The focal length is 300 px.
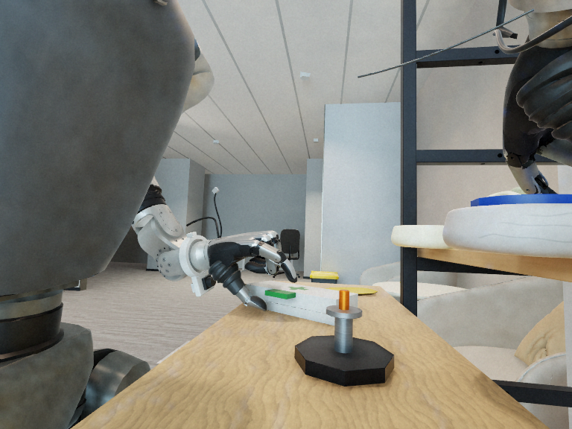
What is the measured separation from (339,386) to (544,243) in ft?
0.484

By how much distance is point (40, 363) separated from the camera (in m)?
0.243

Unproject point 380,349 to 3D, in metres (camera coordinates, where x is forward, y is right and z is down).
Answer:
(0.233, 0.074, 0.106)

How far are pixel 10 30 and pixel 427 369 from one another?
0.343 m

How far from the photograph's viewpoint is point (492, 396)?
0.617 feet

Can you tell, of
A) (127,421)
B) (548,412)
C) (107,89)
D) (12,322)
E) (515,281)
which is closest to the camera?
(127,421)

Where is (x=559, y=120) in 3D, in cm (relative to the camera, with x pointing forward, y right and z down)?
(17.0, 15.7, -5.4)

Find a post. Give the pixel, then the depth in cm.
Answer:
(357, 354), 22.1 cm

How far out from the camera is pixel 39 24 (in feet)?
0.544

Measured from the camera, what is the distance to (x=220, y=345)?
261 millimetres

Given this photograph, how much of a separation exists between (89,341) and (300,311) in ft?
0.737

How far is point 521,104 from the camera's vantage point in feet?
0.608

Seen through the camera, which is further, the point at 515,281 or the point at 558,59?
the point at 515,281

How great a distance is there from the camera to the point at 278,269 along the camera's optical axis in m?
0.388

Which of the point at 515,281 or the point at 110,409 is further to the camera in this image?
the point at 515,281

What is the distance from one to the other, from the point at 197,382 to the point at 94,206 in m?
0.160

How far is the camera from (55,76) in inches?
7.12

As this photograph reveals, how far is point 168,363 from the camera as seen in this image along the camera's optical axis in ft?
0.725

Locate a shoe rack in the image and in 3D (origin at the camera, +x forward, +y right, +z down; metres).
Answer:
[407, 140], at (0.510, 0.208, -0.127)
